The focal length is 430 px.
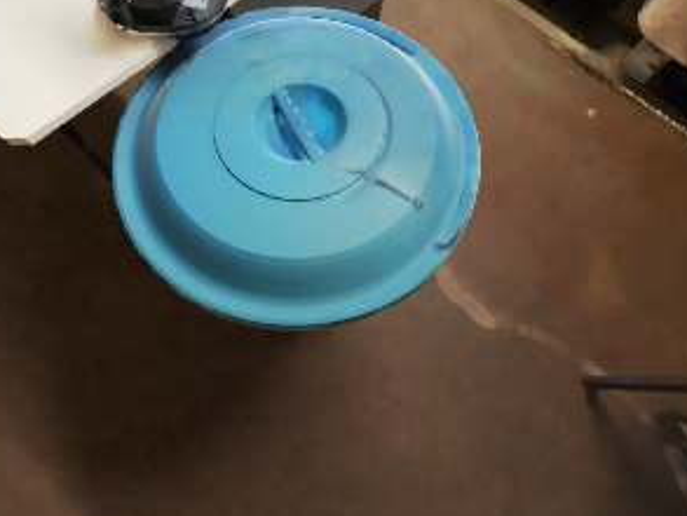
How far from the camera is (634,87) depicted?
68.04 inches

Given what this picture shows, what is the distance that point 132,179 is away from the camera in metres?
0.63

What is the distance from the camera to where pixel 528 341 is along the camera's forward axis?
1427mm

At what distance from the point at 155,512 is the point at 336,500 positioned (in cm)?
47.8

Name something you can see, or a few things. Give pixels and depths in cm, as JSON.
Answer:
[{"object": "blue drum lid", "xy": [291, 212], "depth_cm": 57.7}]

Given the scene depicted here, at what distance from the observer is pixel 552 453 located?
1.35 meters

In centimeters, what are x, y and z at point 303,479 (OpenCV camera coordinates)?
(-11.2, 59.8, 126.9)

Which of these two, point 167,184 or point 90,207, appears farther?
point 90,207

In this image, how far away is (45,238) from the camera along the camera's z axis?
4.432ft

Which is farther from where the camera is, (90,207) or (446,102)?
(90,207)

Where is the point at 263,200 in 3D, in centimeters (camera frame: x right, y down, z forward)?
(-11.0, -8.5, 58.0)

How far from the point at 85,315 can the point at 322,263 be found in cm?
106.7

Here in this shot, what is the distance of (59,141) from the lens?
143.0cm

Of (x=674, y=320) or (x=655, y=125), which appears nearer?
(x=674, y=320)

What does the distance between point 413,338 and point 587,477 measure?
0.63 m

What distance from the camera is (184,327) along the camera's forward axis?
133.1 centimetres

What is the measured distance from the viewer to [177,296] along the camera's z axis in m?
1.35

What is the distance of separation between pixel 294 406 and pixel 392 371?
0.31 m
